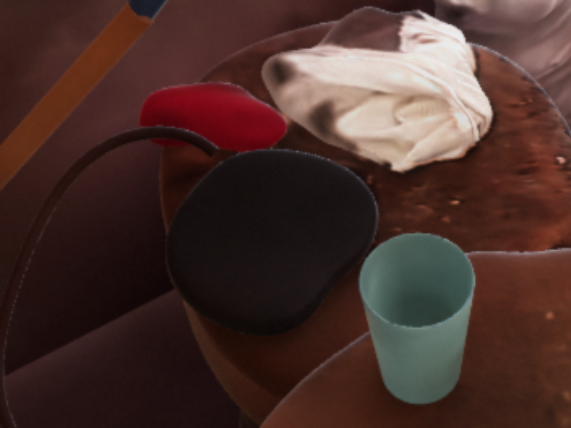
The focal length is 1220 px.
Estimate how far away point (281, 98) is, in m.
1.251
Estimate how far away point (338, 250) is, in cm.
113.7
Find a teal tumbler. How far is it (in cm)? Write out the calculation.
Position in the image: (427, 308)
Edges: (367, 318), (468, 318)
Span in pixels = 468 - 367 = 101 px
Physical span ≈ 6.7 cm
Distance from the camera = focal length · physical span / span in pixels = 1220 · 6.7 / 101 = 80.9 cm
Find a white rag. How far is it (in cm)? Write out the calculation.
Position in the image: (360, 67)
Edges: (310, 131), (465, 53)
Span in pixels = √((465 - 310)² + (131 - 53)²) = 174 px
Physical span ≈ 18.5 cm
Distance from the camera = focal length · physical span / span in pixels = 1220 · 18.5 / 174 = 129.7 cm
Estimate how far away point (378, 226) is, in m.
1.191
